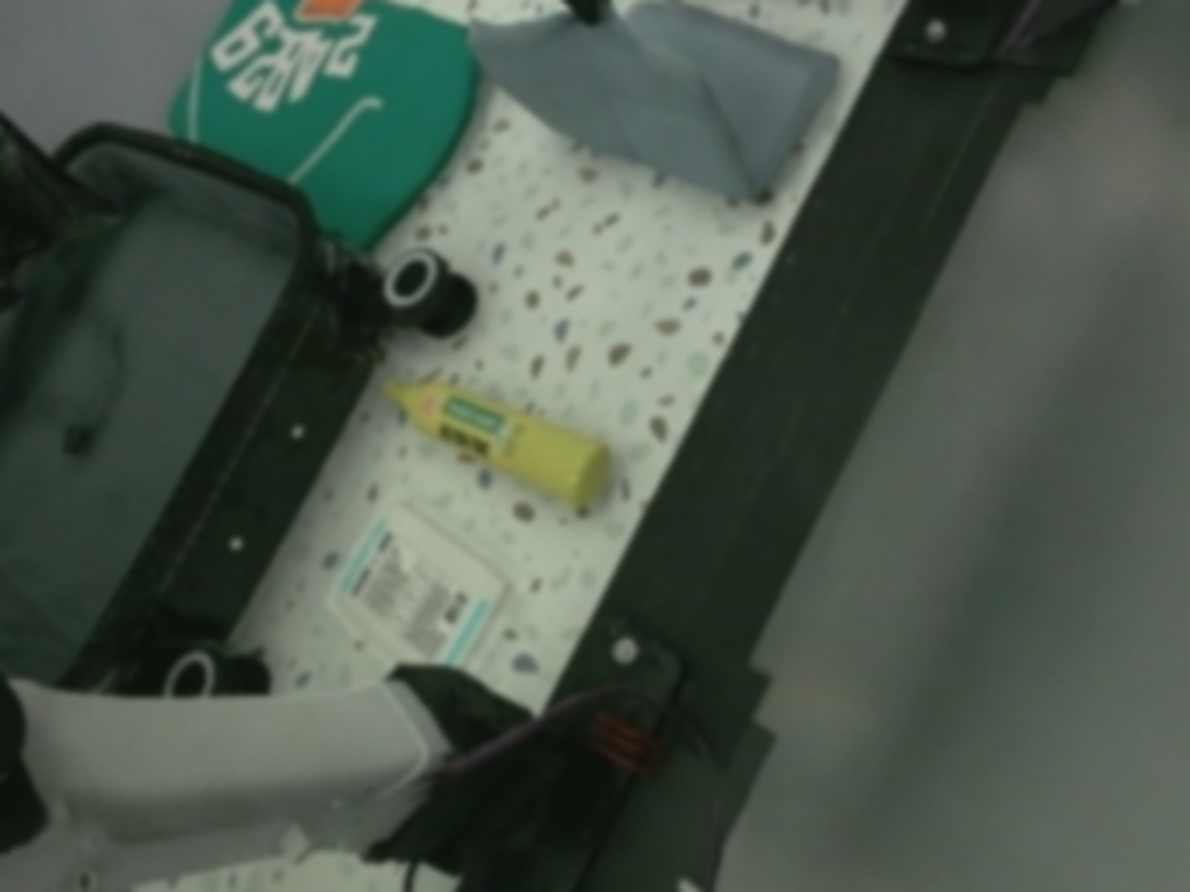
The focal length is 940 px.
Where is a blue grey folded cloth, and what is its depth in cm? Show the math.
Pixel: (743, 103)
Edge pixels: (469, 18), (804, 133)
Apparent span = √((804 − 469)² + (133 − 18)²) = 354 px
Real span ≈ 24.0 cm
Depth = focal length × real span ÷ apparent span = 940 × 24.0 ÷ 354 = 63.7 cm
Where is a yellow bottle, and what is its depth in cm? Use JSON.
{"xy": [470, 432], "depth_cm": 65.6}
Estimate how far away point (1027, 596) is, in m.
0.490
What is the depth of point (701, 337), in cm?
63.7
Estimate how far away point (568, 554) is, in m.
0.625
